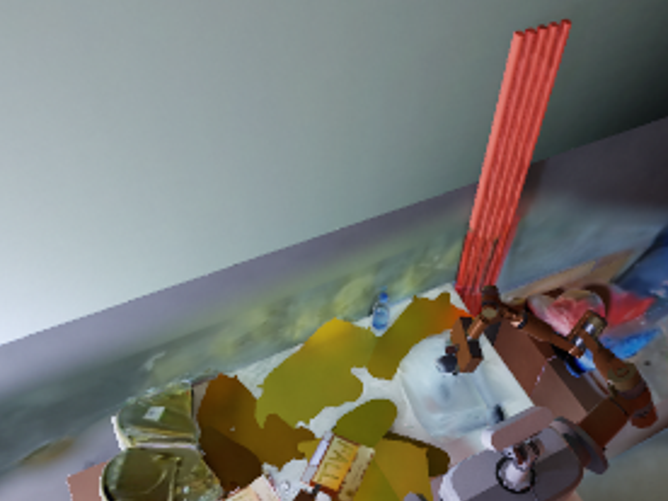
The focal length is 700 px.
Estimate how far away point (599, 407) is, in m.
1.732
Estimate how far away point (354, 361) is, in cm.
234.7
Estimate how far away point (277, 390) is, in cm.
226.2
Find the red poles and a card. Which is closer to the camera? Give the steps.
Red poles: at (540, 49), depth ≈ 185.4 cm
Card: at (347, 456), depth ≈ 205.4 cm
Comparison: 185.4 < 205.4
Closer to the camera: red poles
